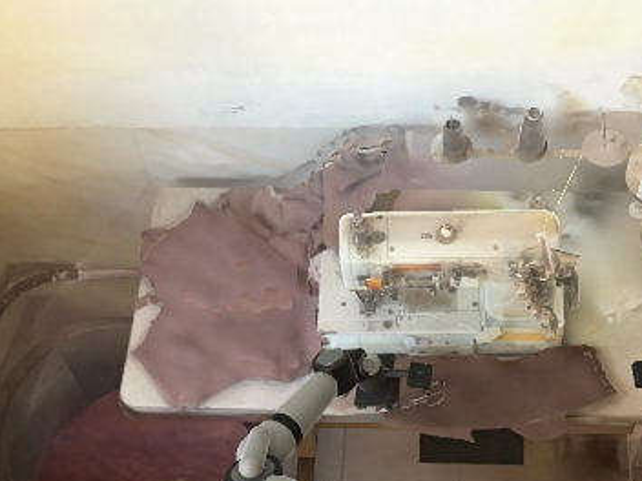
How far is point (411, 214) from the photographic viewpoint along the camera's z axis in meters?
2.088

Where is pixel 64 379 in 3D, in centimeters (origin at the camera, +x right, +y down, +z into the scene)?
(-64.6, 35.3, 303.0)

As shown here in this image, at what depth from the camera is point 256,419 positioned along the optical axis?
7.551 ft

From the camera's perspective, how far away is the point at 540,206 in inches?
82.02

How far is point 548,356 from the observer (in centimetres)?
223.9

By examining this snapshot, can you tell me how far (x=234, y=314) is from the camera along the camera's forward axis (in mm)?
2377

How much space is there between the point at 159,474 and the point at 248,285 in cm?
75.0

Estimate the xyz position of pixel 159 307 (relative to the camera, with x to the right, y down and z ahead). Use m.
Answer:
(-0.328, 0.136, 2.433)

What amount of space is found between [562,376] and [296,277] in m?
0.561

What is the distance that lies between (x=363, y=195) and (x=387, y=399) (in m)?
0.466

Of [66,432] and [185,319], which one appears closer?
[185,319]

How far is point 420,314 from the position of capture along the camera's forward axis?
2240 millimetres

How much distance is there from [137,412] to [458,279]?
689 mm

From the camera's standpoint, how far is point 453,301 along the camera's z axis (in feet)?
7.376

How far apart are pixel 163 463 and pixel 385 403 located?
1.030 metres

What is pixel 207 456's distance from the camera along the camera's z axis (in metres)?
2.915

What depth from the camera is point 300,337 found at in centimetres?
233.5

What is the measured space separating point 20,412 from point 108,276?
39.1cm

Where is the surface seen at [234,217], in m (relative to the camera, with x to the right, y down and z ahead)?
(-0.180, -0.047, 2.487)
